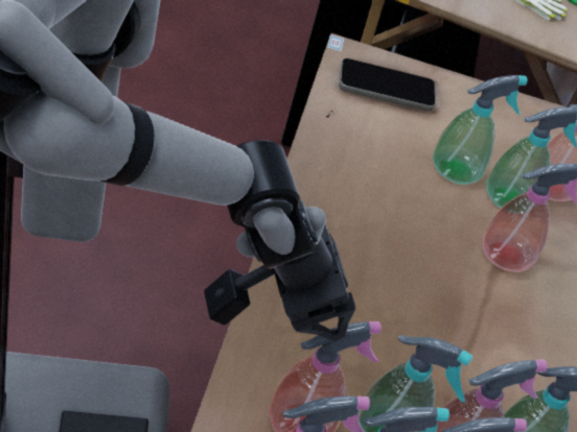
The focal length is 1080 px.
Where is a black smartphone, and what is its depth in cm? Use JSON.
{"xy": [352, 75], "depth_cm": 179.6}
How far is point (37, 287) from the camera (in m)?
2.299
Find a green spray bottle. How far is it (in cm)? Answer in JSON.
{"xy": [455, 157], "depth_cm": 166.0}
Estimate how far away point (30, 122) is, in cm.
75.3
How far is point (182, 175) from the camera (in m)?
0.857
